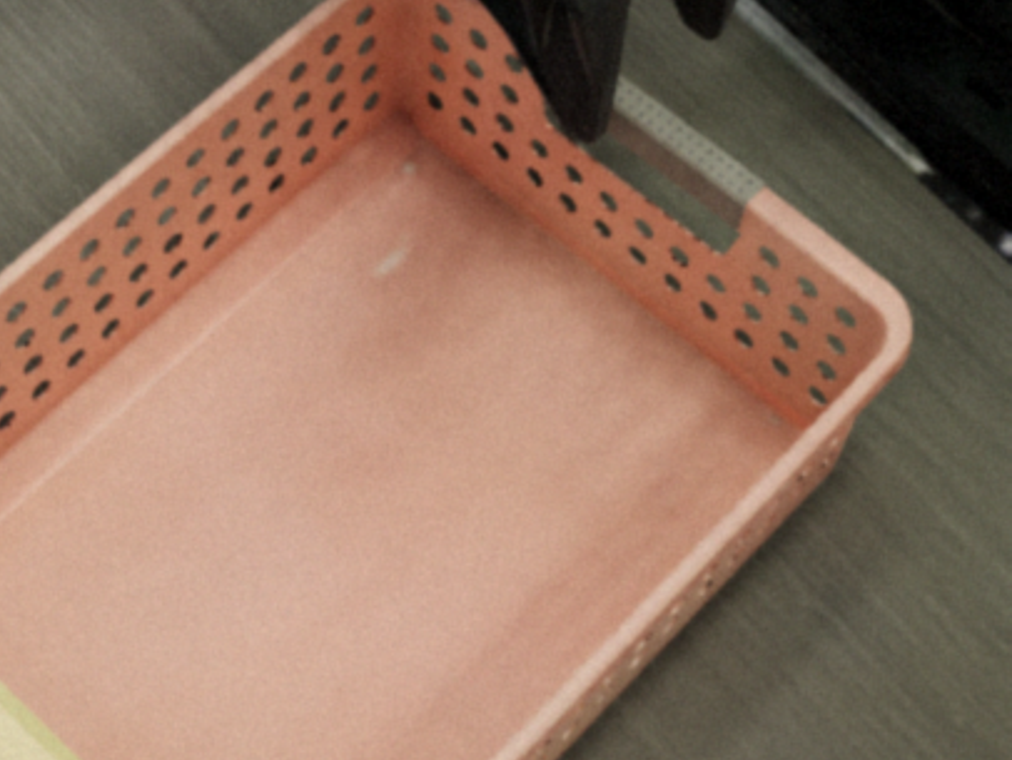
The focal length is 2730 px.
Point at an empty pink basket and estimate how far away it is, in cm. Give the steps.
Location: (350, 529)
Edge pixels: (124, 169), (639, 672)
Apparent size = √((639 - 124)² + (672 - 169)²) = 720 px
Actual size ≈ 21.9 cm
Distance = focal length × actual size / apparent size = 2730 × 21.9 / 720 = 83.0 cm
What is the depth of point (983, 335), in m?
0.890
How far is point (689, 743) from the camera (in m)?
0.815
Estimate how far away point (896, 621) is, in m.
0.835
